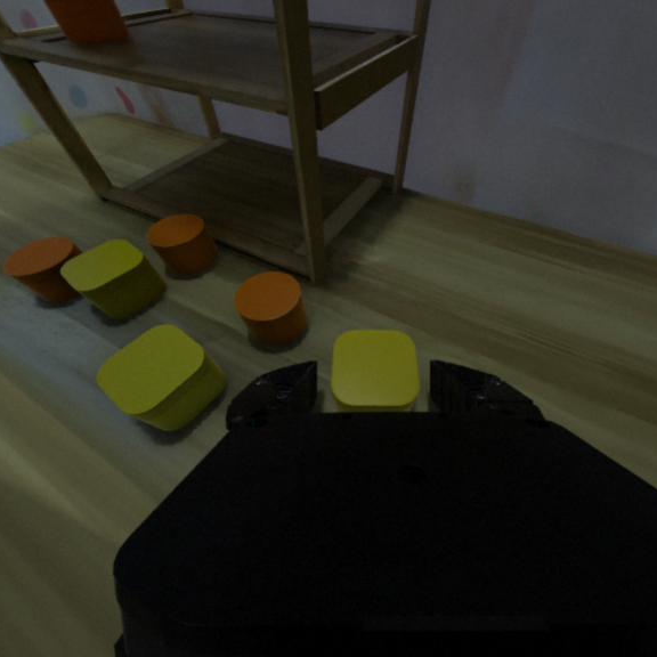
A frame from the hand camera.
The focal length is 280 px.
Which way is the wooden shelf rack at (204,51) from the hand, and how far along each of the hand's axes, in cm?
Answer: 14.1 cm left, then 26.1 cm up, then 7.1 cm forward
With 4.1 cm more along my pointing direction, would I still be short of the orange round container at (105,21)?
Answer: yes
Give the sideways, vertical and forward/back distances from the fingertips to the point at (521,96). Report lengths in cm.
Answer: 15.0 cm right, then 25.0 cm up, then 10.7 cm forward
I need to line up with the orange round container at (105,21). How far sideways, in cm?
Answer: 23.2 cm left
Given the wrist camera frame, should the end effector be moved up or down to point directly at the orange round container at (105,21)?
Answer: up
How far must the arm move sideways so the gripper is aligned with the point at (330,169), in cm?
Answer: 5.1 cm left
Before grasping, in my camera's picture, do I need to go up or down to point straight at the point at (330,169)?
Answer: up
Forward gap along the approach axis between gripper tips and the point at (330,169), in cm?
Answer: 21.8 cm
